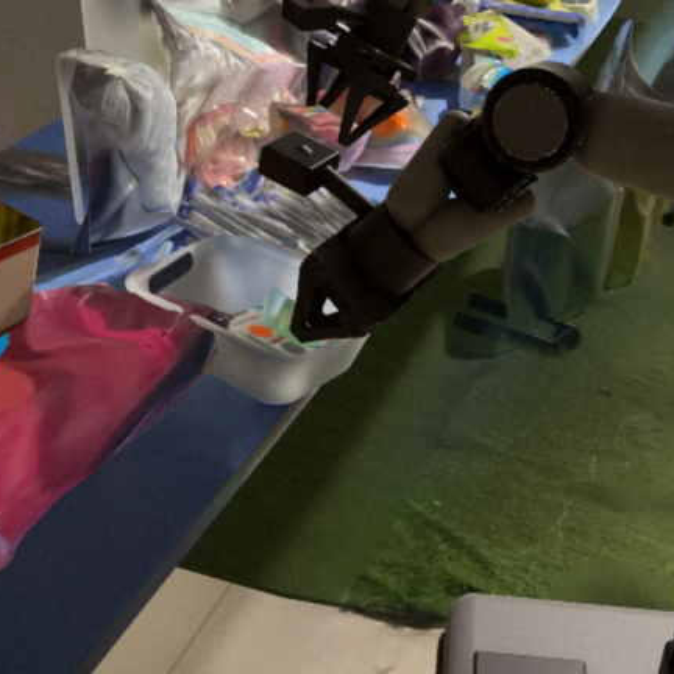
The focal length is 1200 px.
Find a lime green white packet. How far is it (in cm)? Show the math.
Position in the image: (507, 41)
Edge pixels: (462, 24), (548, 56)
Size in the image = √((548 - 462)² + (56 - 24)²) = 92 px
Real size ≈ 14.6 cm
Distance = focal length × real size / size in the image = 1200 × 14.6 / 92 = 190.4 cm
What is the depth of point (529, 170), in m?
0.74
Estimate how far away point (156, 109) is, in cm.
125.0
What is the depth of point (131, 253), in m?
1.29
